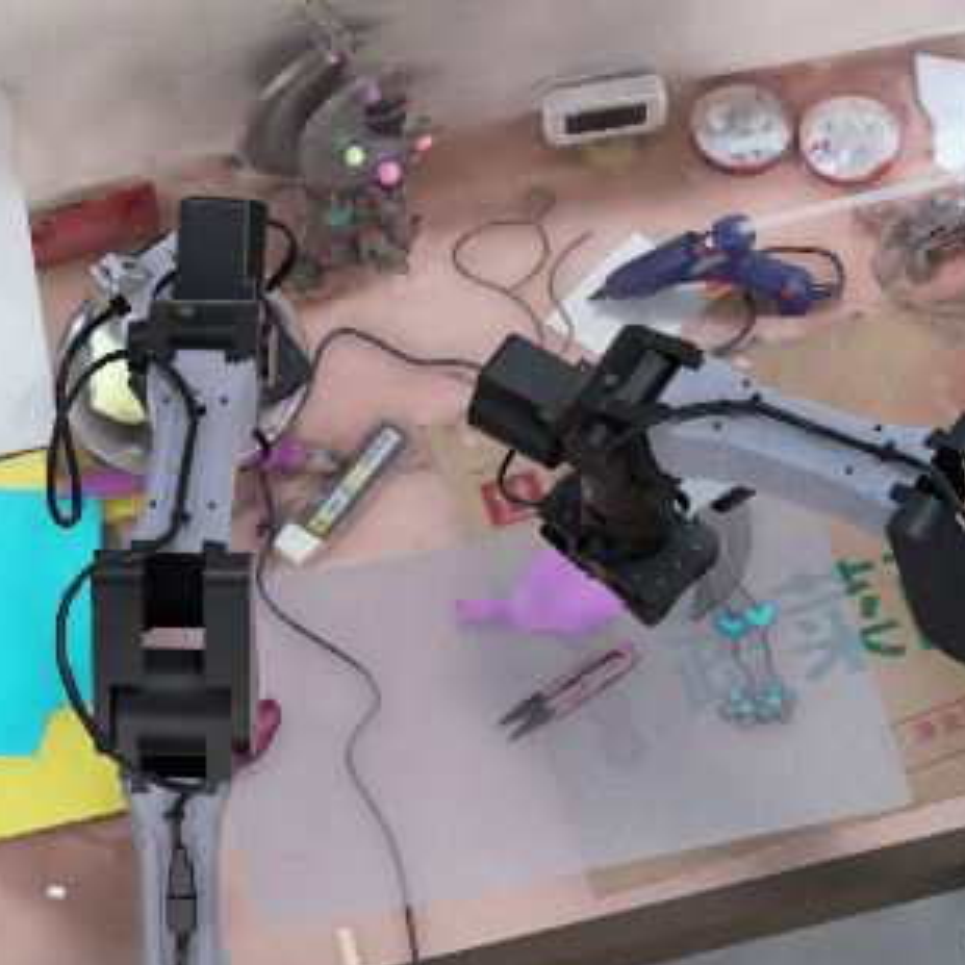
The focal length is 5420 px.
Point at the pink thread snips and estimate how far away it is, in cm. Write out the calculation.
Pixel: (529, 719)
Endpoints: (518, 725), (633, 648)
Apparent span = sqrt((633 - 518)^2 + (725 - 648)^2) = 138 px
True span ≈ 9.3 cm
Distance = focal length * true span / apparent span = 5420 * 9.3 / 138 = 365.3 cm
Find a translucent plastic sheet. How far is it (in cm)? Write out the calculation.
Pixel: (407, 822)
Endpoints: (262, 757), (861, 636)
Apparent span = sqrt((861 - 262)^2 + (757 - 636)^2) = 611 px
True span ≈ 39.8 cm
Distance = focal length * true span / apparent span = 5420 * 39.8 / 611 = 353.1 cm
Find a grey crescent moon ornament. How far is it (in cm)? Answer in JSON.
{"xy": [301, 123], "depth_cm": 353.5}
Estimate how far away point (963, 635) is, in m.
3.150
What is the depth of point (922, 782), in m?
3.501
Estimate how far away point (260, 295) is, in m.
3.333
